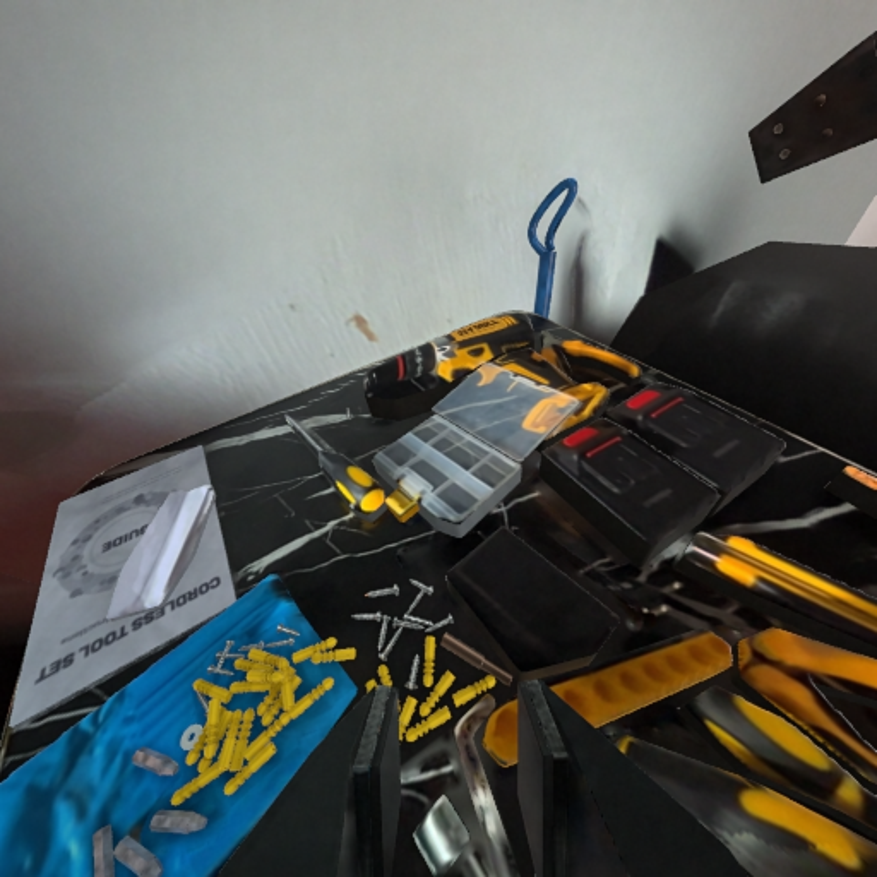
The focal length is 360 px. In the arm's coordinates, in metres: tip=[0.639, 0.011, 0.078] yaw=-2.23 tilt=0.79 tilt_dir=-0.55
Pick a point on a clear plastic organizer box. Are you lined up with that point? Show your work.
Clear plastic organizer box: at (423, 477)
Spot straight below the gripper: (477, 767)
Gap right in the picture ~ -0.026 m
Gap up in the picture ~ 0.157 m
Picture right, in the arm's axes = (cos(yaw), sin(yaw)) = (cos(-2.23), sin(-2.23)) = (-0.612, -0.790)
Picture up, in the arm's axes = (-sin(yaw), cos(yaw)) = (0.790, -0.612)
Move = gap right * picture right + gap up * picture up = -0.026 * (-0.612, -0.790) + 0.157 * (0.790, -0.612) = (0.140, -0.076) m
Goal = tip + move = (0.639, 0.011) + (0.140, -0.076) = (0.779, -0.065) m
Distance to move = sqrt(0.140**2 + (-0.076)**2) = 0.159 m
Lined up (within 0.02 m)? 0.159 >= 0.02, so no
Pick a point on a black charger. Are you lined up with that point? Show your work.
Black charger: at (533, 593)
Spot straight below the gripper: (477, 767)
Gap right in the picture ~ 0.036 m
Gap up in the picture ~ 0.067 m
Picture right, in the arm's axes = (cos(yaw), sin(yaw)) = (cos(-2.23), sin(-2.23)) = (-0.612, -0.790)
Picture up, in the arm's axes = (-sin(yaw), cos(yaw)) = (0.790, -0.612)
Move = gap right * picture right + gap up * picture up = 0.036 * (-0.612, -0.790) + 0.067 * (0.790, -0.612) = (0.031, -0.069) m
Goal = tip + move = (0.639, 0.011) + (0.031, -0.069) = (0.670, -0.058) m
Distance to move = sqrt(0.031**2 + (-0.069)**2) = 0.076 m
Lined up (within 0.02 m)? 0.076 >= 0.02, so no
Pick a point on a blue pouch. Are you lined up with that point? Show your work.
Blue pouch: at (163, 699)
Spot straight below the gripper: (477, 767)
Gap right in the picture ~ -0.164 m
Gap up in the picture ~ 0.027 m
Picture right, in the arm's axes = (cos(yaw), sin(yaw)) = (cos(-2.23), sin(-2.23)) = (-0.612, -0.790)
Picture up, in the arm's axes = (-sin(yaw), cos(yaw)) = (0.790, -0.612)
Move = gap right * picture right + gap up * picture up = -0.164 * (-0.612, -0.790) + 0.027 * (0.790, -0.612) = (0.122, 0.113) m
Goal = tip + move = (0.639, 0.011) + (0.122, 0.113) = (0.761, 0.124) m
Distance to move = sqrt(0.122**2 + 0.113**2) = 0.166 m
Lined up (within 0.02 m)? 0.166 >= 0.02, so no
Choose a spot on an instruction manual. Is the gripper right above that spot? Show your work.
Instruction manual: at (71, 596)
Spot straight below the gripper: (477, 767)
Gap right in the picture ~ -0.270 m
Gap up in the picture ~ 0.088 m
Picture right, in the arm's axes = (cos(yaw), sin(yaw)) = (cos(-2.23), sin(-2.23)) = (-0.612, -0.790)
Picture up, in the arm's axes = (-sin(yaw), cos(yaw)) = (0.790, -0.612)
Move = gap right * picture right + gap up * picture up = -0.270 * (-0.612, -0.790) + 0.088 * (0.790, -0.612) = (0.235, 0.159) m
Goal = tip + move = (0.639, 0.011) + (0.235, 0.159) = (0.874, 0.170) m
Distance to move = sqrt(0.235**2 + 0.159**2) = 0.284 m
Lined up (within 0.02 m)? 0.284 >= 0.02, so no
